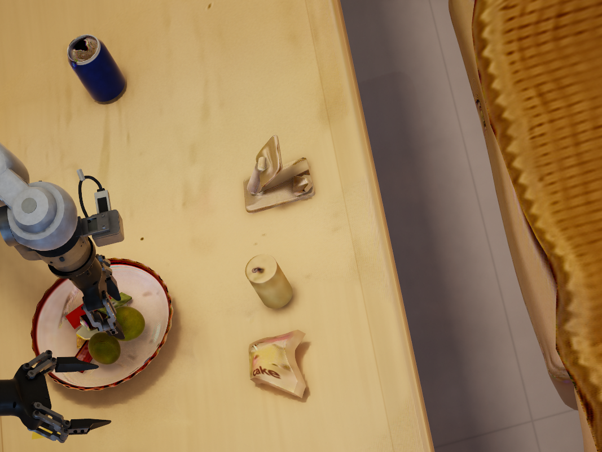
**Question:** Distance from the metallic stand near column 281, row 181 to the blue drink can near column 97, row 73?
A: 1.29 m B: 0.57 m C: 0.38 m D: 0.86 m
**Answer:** C

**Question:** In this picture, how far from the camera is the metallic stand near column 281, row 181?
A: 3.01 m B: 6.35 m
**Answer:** A

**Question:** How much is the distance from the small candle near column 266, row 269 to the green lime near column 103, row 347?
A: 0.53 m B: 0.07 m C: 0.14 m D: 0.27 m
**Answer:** D

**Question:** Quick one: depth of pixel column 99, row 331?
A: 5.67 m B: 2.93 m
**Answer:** B

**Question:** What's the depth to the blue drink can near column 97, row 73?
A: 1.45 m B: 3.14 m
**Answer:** B

